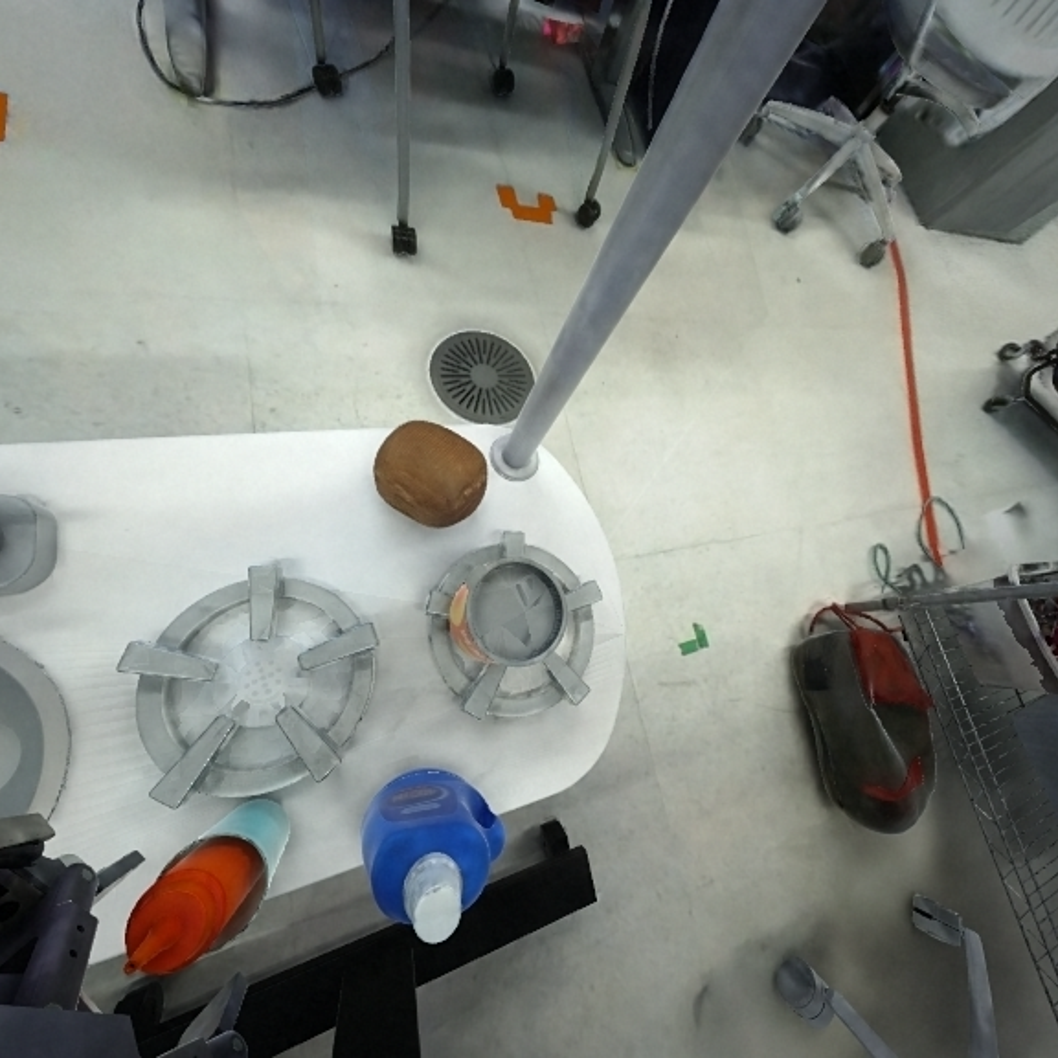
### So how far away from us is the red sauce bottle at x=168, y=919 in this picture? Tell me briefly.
16.7 centimetres.

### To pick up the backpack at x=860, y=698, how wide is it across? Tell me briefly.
Approximately 24.0 centimetres.

